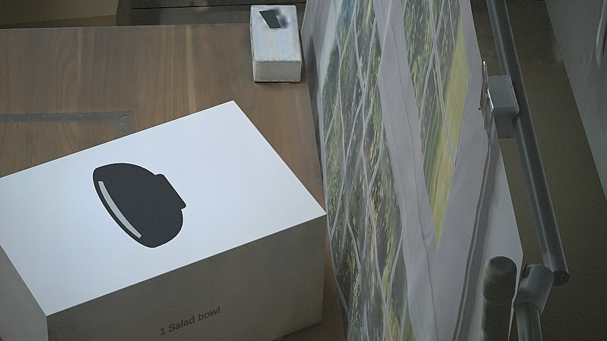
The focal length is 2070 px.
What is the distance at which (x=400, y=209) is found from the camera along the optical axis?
2.35 metres

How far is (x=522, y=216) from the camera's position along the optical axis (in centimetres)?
423.8

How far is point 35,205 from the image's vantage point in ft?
8.68

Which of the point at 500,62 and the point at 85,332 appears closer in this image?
the point at 500,62

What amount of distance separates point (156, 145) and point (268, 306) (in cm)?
26.1

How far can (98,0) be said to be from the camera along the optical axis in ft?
13.98

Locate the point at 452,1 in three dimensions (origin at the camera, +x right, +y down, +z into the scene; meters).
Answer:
(0.148, -0.167, 2.052)

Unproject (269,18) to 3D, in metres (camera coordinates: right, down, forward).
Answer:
(-0.053, -0.235, 3.204)

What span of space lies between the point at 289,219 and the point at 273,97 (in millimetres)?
528

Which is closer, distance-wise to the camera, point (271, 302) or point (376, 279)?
point (376, 279)

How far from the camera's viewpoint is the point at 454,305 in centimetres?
197.3

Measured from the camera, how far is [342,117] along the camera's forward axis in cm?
287.1

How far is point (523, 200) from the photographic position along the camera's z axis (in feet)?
14.03

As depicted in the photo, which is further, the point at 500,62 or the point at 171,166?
the point at 171,166

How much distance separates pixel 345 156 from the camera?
9.189ft

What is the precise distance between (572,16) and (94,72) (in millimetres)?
1637

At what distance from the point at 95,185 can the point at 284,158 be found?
0.43m
